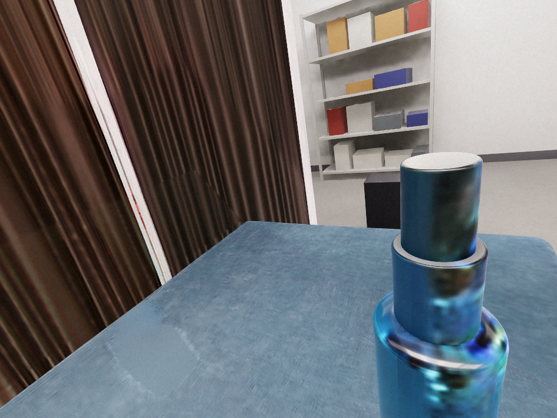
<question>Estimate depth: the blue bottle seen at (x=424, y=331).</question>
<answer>Maybe 8 centimetres.</answer>
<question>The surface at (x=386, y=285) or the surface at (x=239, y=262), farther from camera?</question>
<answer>The surface at (x=239, y=262) is the more distant one.</answer>
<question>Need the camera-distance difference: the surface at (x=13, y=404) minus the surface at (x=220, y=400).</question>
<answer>Something like 4 centimetres.</answer>
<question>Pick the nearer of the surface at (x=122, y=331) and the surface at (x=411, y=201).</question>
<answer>That would be the surface at (x=411, y=201).</answer>
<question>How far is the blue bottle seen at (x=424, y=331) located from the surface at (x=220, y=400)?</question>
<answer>Around 27 centimetres, point to point.</answer>
